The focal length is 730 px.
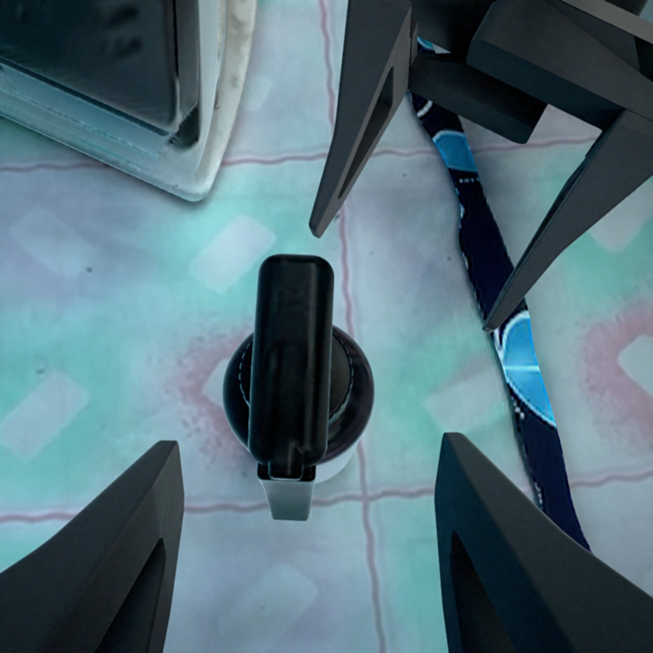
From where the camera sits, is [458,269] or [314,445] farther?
[458,269]

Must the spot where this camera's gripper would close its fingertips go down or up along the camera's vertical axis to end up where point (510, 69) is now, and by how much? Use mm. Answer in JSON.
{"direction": "up", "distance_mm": 105}

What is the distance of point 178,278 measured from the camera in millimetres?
320

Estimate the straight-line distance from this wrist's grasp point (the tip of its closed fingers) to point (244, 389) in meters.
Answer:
0.071

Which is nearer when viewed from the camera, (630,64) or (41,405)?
(630,64)

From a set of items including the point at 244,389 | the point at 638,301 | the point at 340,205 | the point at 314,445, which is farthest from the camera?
the point at 638,301

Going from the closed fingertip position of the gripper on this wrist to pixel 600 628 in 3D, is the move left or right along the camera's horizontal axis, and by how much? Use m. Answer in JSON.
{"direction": "right", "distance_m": 0.026}

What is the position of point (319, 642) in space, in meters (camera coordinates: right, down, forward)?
(-0.003, 0.122, 0.282)

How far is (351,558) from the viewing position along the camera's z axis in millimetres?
290

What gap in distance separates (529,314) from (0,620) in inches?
11.03

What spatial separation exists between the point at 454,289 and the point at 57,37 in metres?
0.184

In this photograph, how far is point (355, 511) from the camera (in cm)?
29.5

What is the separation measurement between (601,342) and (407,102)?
0.463 feet

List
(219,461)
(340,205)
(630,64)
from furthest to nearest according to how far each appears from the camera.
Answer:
(219,461) > (340,205) > (630,64)

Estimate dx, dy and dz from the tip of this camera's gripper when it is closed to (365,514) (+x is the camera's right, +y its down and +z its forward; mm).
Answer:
(18, 54, 179)

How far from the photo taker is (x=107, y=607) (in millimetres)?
80

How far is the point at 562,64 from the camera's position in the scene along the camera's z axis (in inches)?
8.86

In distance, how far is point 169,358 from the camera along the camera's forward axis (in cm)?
31.1

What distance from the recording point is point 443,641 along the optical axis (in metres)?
0.283

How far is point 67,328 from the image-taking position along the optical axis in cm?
31.4

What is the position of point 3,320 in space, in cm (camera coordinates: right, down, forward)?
(-13.9, -0.3, 31.4)

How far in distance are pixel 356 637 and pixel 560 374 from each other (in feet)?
0.448

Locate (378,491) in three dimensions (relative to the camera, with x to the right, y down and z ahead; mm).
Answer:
(21, 67, 297)

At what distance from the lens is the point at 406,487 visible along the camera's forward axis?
0.298m

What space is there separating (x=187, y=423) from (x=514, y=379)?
0.453 ft

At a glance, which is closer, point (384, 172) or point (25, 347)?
point (25, 347)

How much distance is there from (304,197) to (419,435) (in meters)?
0.118
